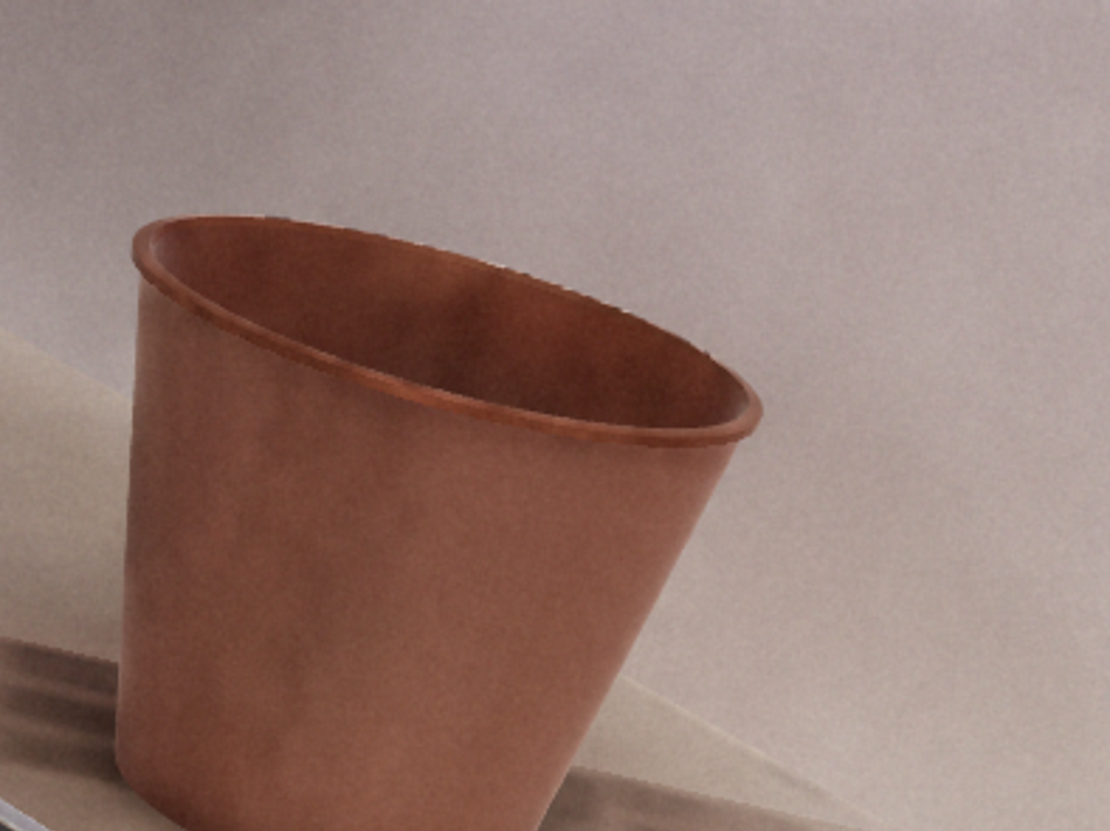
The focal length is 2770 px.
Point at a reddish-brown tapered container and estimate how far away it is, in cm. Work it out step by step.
Location: (485, 488)
Edges: (126, 500), (642, 629)
Apparent size = sqrt((642 - 126)^2 + (629 - 500)^2) = 532 px
True size: about 10.0 cm
Depth = focal length * true size / apparent size = 2770 * 10.0 / 532 = 52.1 cm
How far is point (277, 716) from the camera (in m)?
0.51
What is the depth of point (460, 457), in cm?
48.4
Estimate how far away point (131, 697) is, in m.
0.54
